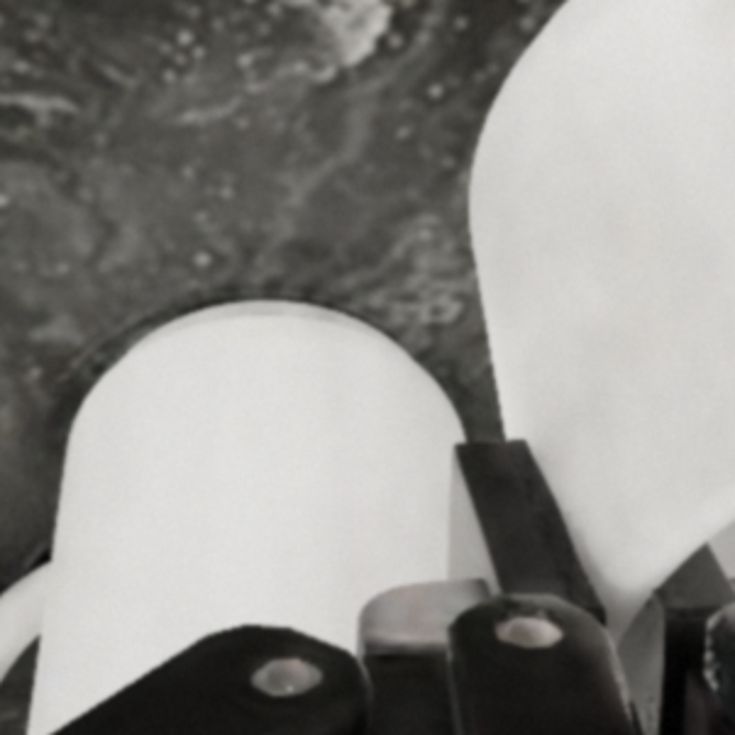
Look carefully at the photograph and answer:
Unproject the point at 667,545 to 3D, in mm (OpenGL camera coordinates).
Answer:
(23, -14, -137)

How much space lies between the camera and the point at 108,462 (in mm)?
286

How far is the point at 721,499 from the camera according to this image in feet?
0.441

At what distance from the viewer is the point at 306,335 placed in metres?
0.297

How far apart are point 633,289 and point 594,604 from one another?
0.033 meters

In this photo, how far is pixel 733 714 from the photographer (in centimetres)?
12.3

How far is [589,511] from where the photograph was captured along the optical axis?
14.9 centimetres

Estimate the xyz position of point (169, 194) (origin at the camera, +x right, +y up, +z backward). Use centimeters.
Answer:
(-3.5, 3.1, -29.6)

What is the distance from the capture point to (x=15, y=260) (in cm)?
30.4

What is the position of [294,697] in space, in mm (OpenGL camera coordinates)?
(-5, -22, -117)

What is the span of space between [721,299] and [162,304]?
0.588ft

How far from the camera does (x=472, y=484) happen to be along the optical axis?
15.9 cm

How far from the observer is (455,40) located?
0.915ft

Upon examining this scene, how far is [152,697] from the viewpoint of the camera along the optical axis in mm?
116
